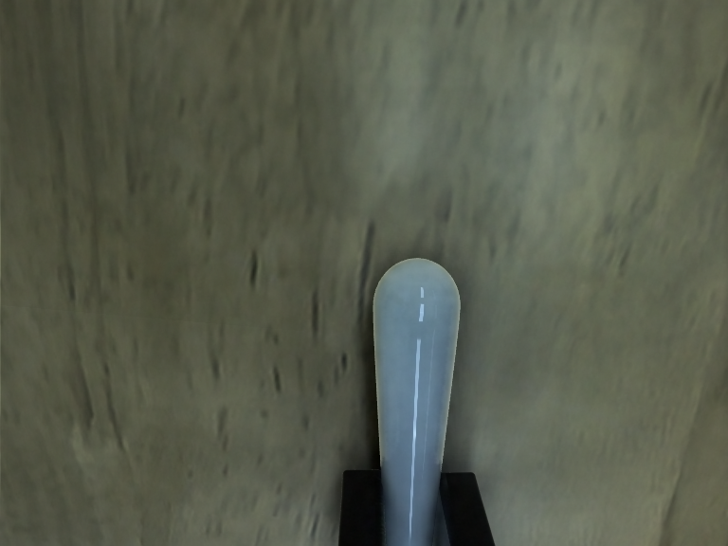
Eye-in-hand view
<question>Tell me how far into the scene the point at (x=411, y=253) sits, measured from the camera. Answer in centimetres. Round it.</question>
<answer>11 centimeters or so.</answer>
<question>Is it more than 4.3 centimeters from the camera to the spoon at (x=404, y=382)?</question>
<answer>Yep.</answer>
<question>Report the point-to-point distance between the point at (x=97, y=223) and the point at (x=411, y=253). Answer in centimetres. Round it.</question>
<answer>5 centimeters</answer>
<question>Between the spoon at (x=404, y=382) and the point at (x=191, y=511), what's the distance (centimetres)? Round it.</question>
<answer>I'd say 6 centimeters.</answer>
